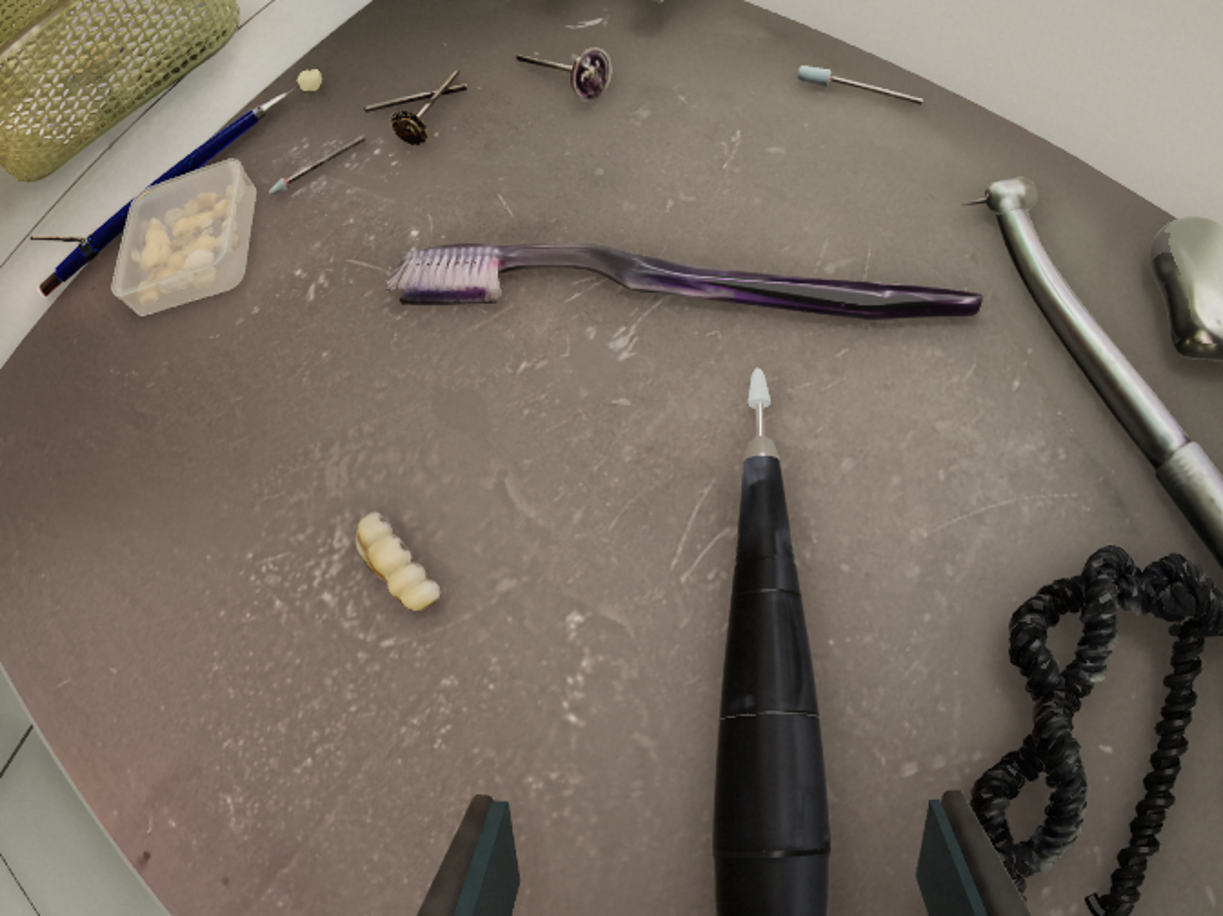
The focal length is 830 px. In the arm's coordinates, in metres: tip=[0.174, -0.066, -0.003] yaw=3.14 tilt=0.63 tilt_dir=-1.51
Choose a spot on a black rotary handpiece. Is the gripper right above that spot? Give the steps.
Black rotary handpiece: pixel (760, 773)
Spot straight below the gripper: (722, 831)
Offset right in the image ≈ 0.009 m
Offset up in the image ≈ 0.014 m
Image right, in the arm's axes = (cos(yaw), sin(yaw)) = (cos(3.14), sin(3.14)) = (-1.000, 0.002)
Image up, in the arm's axes = (-sin(yaw), cos(yaw)) = (-0.002, -1.000)
Move = offset right × image right + offset up × image up = 0.009 × (-1.000, 0.002) + 0.014 × (-0.002, -1.000) = (-0.009, -0.014) m
New position = tip + move = (0.174, -0.066) + (-0.009, -0.014) = (0.165, -0.080) m
Length of the move = √((-0.009)² + (-0.014)²) = 0.017 m
Lined up (within 0.02 m)? 0.017 < 0.02, so yes
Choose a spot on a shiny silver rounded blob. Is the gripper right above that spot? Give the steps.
Shiny silver rounded blob: pixel (1220, 264)
Spot straight below the gripper: (722, 831)
Offset right in the image ≈ 0.171 m
Offset up in the image ≈ 0.160 m
Image right, in the arm's axes = (cos(yaw), sin(yaw)) = (cos(3.14), sin(3.14)) = (-1.000, 0.002)
Image up, in the arm's axes = (-sin(yaw), cos(yaw)) = (-0.002, -1.000)
Move = offset right × image right + offset up × image up = 0.171 × (-1.000, 0.002) + 0.160 × (-0.002, -1.000) = (-0.171, -0.160) m
New position = tip + move = (0.174, -0.066) + (-0.171, -0.160) = (0.003, -0.226) m
Length of the move = √((-0.171)² + (-0.160)²) = 0.234 m
Lined up (within 0.02 m)? 0.234 ≥ 0.02, so no
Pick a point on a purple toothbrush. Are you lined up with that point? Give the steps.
Purple toothbrush: pixel (796, 295)
Spot straight below the gripper: (722, 831)
Offset right in the image ≈ 0.025 m
Offset up in the image ≈ 0.154 m
Image right, in the arm's axes = (cos(yaw), sin(yaw)) = (cos(3.14), sin(3.14)) = (-1.000, 0.002)
Image up, in the arm's axes = (-sin(yaw), cos(yaw)) = (-0.002, -1.000)
Move = offset right × image right + offset up × image up = 0.025 × (-1.000, 0.002) + 0.154 × (-0.002, -1.000) = (-0.025, -0.154) m
New position = tip + move = (0.174, -0.066) + (-0.025, -0.154) = (0.149, -0.220) m
Length of the move = √((-0.025)² + (-0.154)²) = 0.156 m
Lined up (within 0.02 m)? 0.156 ≥ 0.02, so no
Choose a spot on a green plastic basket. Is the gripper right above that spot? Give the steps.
Green plastic basket: pixel (162, 73)
Spot straight below the gripper: (722, 831)
Offset right in the image ≈ -0.271 m
Offset up in the image ≈ 0.307 m
Image right, in the arm's axes = (cos(yaw), sin(yaw)) = (cos(3.14), sin(3.14)) = (-1.000, 0.002)
Image up, in the arm's axes = (-sin(yaw), cos(yaw)) = (-0.002, -1.000)
Move = offset right × image right + offset up × image up = -0.271 × (-1.000, 0.002) + 0.307 × (-0.002, -1.000) = (0.270, -0.308) m
New position = tip + move = (0.174, -0.066) + (0.270, -0.308) = (0.444, -0.374) m
Length of the move = √(0.270² + (-0.308)²) = 0.410 m
Lined up (within 0.02 m)? 0.410 ≥ 0.02, so no
